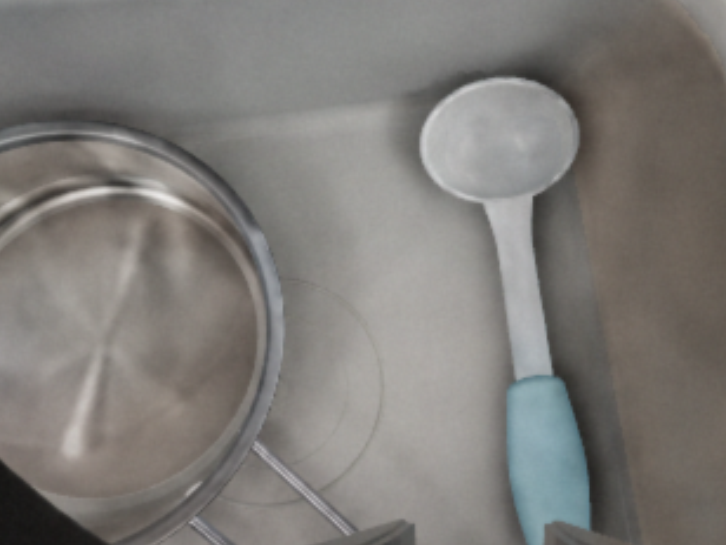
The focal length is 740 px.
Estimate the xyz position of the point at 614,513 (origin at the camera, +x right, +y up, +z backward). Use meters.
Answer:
(0.065, -0.062, -0.186)

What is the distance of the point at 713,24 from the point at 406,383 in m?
0.11

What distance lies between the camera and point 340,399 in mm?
197

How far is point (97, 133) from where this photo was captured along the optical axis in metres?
0.18

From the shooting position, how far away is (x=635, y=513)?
0.18 meters

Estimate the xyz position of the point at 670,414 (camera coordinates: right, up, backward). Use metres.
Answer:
(0.071, -0.033, -0.164)

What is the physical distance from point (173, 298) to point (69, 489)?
52mm

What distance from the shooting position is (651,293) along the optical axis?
16.6 cm

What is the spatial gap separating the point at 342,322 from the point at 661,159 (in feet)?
0.30

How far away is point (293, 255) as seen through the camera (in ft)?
0.67

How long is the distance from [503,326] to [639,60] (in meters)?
0.08

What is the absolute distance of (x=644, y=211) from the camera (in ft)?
0.54

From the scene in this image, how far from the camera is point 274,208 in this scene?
20.6 cm

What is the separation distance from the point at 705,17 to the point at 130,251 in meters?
0.15

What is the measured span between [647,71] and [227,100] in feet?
0.34

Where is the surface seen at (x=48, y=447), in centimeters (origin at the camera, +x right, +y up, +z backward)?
(-7.6, -4.3, -20.2)

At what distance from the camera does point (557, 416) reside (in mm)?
183

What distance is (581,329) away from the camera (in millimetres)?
193
